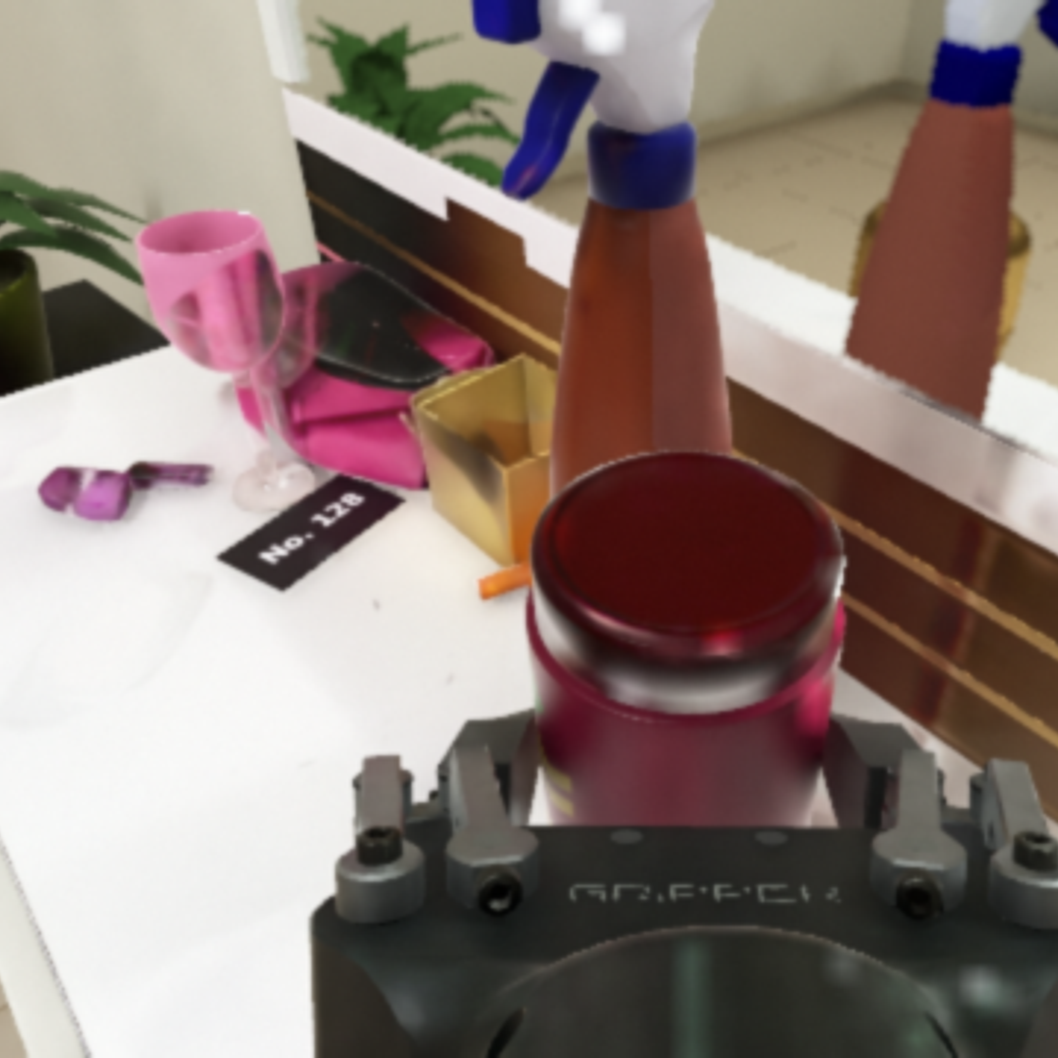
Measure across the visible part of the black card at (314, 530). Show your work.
True size ~ 8.4 cm
Edge pixels: (247, 575), (378, 488)
Size in the image = sqrt((378 - 247)**2 + (575 - 488)**2) = 157 px
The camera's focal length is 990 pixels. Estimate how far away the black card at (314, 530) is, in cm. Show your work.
Distance = focal length * true size / size in the image = 990 * 8.4 / 157 = 53.0 cm
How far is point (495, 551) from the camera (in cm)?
48.1
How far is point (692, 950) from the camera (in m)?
0.085
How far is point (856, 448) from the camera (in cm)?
37.1
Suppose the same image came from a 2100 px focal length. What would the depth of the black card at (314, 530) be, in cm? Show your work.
Distance = focal length * true size / size in the image = 2100 * 8.4 / 157 = 112.4 cm
